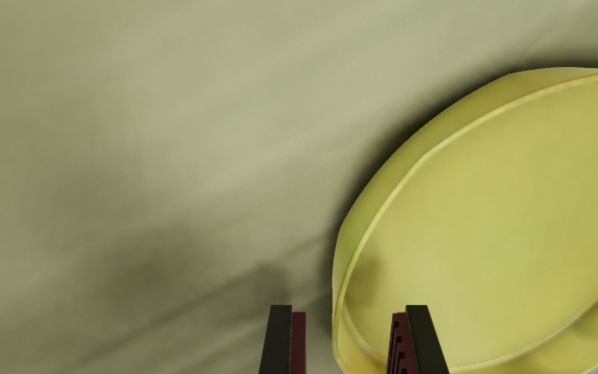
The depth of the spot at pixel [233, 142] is 119 millimetres.
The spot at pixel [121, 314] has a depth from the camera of 135 millimetres.
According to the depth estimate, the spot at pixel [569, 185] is 148 millimetres from the camera.
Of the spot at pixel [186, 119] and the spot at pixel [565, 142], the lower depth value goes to the spot at pixel [186, 119].
